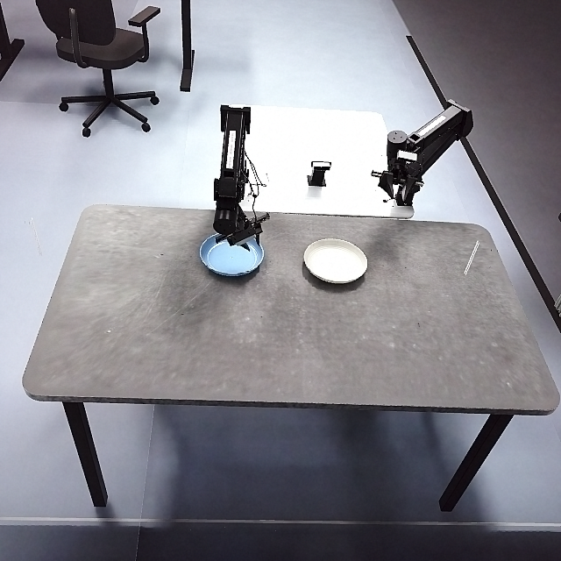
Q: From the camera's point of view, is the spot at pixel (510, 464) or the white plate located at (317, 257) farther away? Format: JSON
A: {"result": "spot at pixel (510, 464)"}
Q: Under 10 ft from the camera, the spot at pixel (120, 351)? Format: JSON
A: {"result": true}
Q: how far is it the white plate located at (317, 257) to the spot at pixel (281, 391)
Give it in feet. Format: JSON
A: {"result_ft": 1.7}
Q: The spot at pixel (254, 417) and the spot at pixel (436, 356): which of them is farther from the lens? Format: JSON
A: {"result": "spot at pixel (254, 417)"}
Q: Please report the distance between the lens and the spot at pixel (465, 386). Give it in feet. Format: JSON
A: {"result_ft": 5.0}
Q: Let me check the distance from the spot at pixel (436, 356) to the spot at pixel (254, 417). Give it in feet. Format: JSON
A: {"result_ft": 3.0}
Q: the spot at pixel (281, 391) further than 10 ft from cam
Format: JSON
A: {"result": false}
